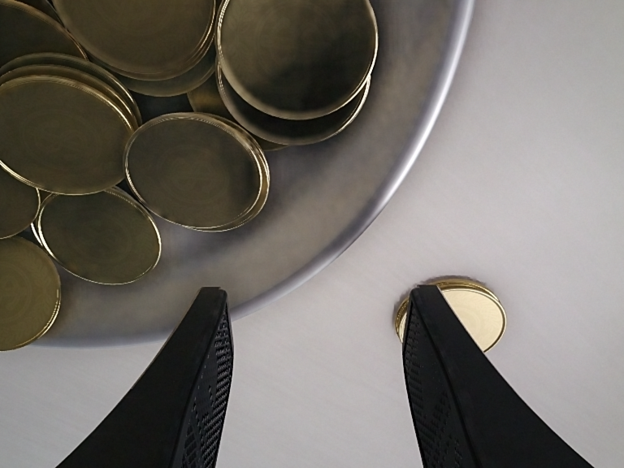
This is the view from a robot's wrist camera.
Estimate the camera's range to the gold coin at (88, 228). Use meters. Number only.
0.144
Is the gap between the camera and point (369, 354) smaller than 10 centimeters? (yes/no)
No.
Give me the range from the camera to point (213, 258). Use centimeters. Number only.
15.1
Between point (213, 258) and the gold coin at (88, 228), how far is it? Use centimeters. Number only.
3.4
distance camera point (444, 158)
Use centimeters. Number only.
13.7
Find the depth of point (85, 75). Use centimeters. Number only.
11.4
